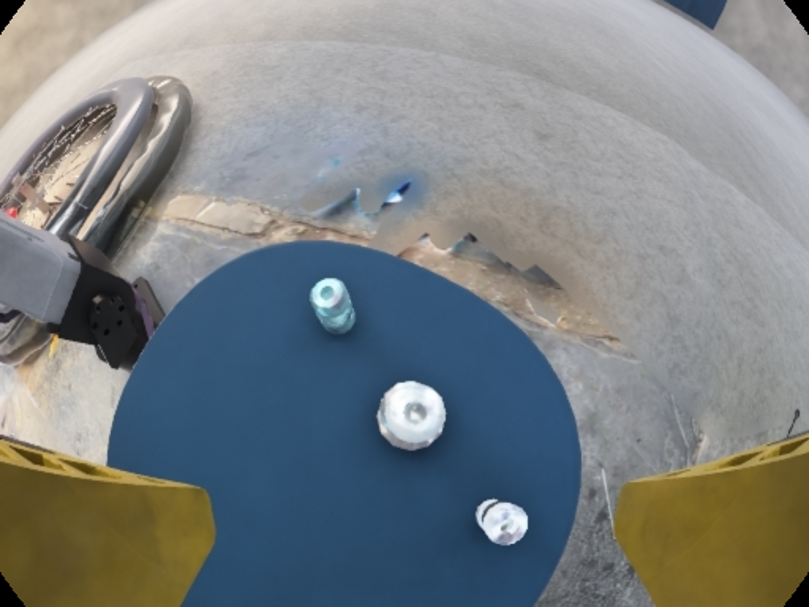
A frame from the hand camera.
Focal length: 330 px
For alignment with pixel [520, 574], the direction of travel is right.
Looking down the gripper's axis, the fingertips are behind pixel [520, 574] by 2.2 inches.
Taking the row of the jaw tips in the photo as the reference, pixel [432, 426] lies above it.
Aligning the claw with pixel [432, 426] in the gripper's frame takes 0.3 inches right and 0.4 inches up.
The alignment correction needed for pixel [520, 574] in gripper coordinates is 1.9 inches right and 2.5 inches down.
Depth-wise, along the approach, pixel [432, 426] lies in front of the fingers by 2.1 inches.
